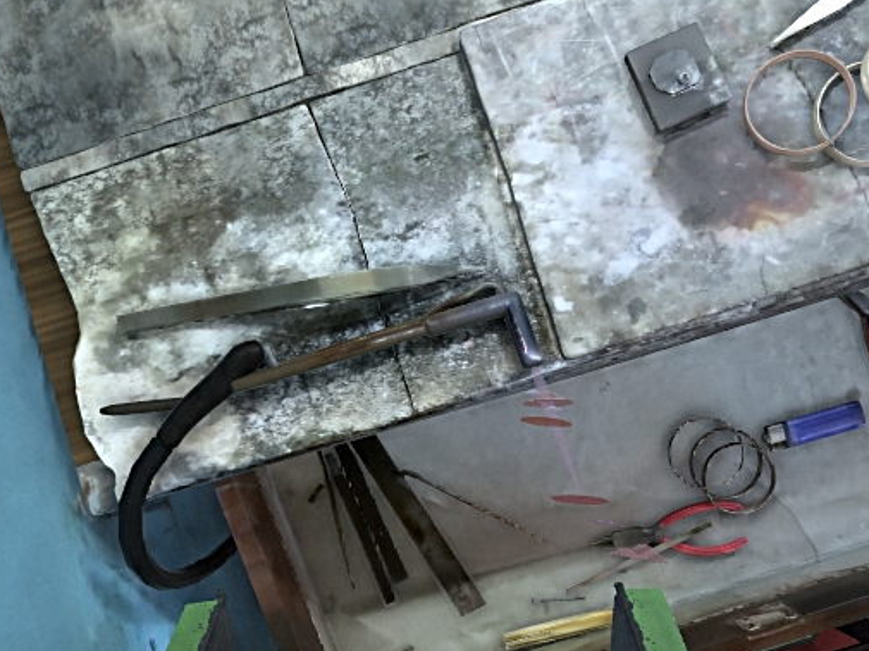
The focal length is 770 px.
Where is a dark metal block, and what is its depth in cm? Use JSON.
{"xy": [682, 68], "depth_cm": 46.3}
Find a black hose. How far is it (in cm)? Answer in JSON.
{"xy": [141, 557], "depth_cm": 50.6}
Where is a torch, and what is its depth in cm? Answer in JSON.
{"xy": [193, 407], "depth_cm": 48.7}
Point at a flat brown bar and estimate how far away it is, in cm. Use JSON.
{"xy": [462, 598], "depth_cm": 68.8}
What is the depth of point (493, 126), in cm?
48.1
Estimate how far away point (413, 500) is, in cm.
68.3
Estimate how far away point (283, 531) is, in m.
0.674
